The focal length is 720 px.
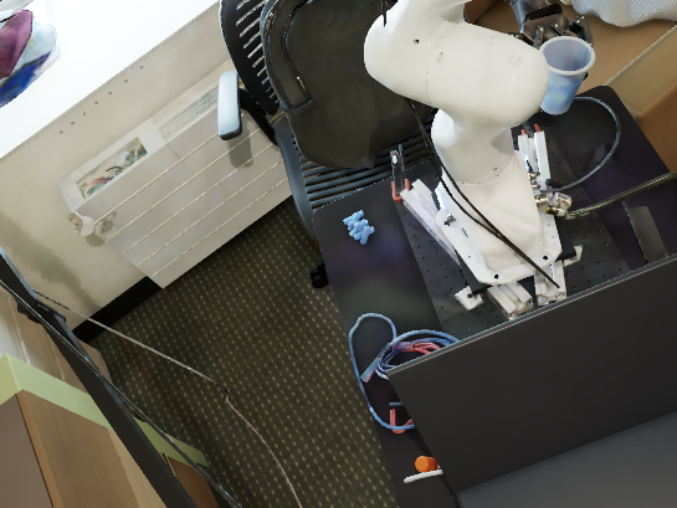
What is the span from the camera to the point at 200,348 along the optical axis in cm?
217.6

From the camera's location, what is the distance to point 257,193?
2.090m

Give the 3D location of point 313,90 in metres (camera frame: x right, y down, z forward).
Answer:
(-0.057, -0.376, 1.647)

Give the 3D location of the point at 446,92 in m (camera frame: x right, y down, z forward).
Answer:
(0.132, -0.197, 0.879)

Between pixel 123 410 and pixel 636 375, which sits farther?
pixel 636 375

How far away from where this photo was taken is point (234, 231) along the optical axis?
215.0cm

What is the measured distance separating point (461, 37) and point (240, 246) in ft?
5.029

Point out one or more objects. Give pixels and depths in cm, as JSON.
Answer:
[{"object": "light blue bars", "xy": [363, 234], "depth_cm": 129.5}]

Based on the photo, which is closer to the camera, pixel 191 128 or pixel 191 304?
pixel 191 128

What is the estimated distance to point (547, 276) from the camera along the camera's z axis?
107.4 cm

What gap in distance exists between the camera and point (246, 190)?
2059mm

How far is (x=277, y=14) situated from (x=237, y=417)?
1104 mm

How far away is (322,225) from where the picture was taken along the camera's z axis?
1.366m

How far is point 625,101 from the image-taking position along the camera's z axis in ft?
4.407

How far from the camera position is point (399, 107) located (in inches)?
66.81

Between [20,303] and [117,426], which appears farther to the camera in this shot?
[20,303]

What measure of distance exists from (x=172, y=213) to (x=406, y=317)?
3.175 ft

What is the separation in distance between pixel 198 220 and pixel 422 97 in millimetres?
1235
